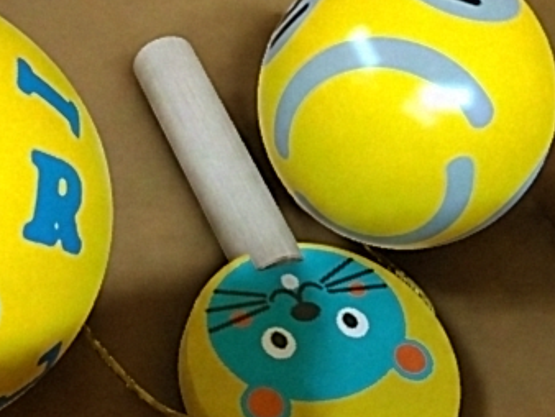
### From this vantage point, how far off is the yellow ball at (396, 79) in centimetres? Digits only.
16.0

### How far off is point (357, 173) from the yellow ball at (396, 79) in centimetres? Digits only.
1.8

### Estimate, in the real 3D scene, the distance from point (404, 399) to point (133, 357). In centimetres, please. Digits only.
4.9

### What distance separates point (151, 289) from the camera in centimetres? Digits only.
17.9

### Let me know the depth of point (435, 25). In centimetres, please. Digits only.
16.2

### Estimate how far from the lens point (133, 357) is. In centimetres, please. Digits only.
16.8

